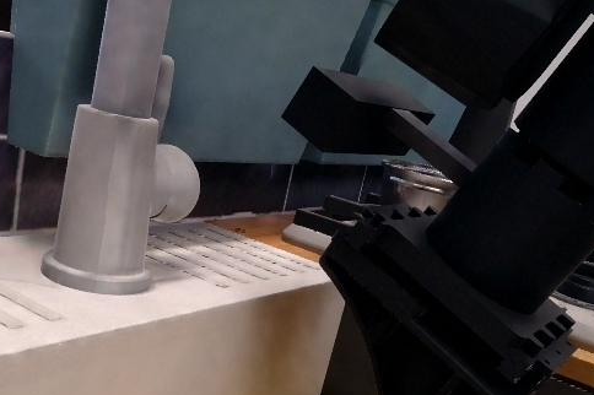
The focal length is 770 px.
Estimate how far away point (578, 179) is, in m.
0.292
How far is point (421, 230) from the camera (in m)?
0.331
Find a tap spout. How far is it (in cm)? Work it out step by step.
Location: (134, 33)
Edges: (99, 49), (160, 59)
Size in pixels = sqrt((160 - 99)^2 + (59 - 49)^2) = 62 px
True size ≈ 2.5 cm
Depth = focal length * true size / size in pixels = 770 * 2.5 / 62 = 31.0 cm
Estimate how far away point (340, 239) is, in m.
0.326
